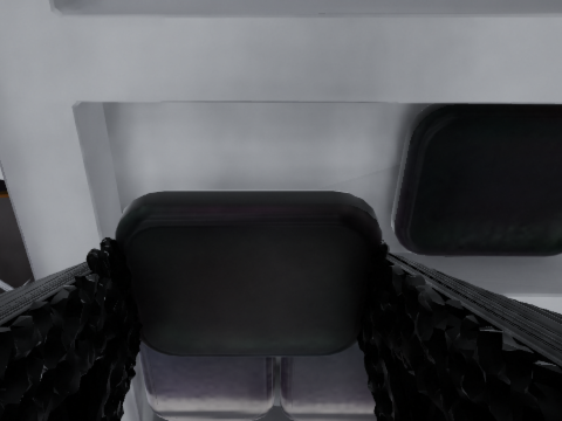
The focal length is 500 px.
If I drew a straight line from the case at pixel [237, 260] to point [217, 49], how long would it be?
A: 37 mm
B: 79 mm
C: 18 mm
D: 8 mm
A
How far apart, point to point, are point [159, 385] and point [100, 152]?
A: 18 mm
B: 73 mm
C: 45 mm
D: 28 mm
B
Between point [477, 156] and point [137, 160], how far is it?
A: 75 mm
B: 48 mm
A
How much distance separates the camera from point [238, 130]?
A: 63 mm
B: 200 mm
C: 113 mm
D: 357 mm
C
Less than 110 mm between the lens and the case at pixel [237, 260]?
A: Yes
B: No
A
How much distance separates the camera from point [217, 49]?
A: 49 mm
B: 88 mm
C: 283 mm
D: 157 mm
B
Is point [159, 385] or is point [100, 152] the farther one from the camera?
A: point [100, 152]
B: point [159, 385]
B
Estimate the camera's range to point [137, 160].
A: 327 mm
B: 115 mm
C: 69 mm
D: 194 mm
B
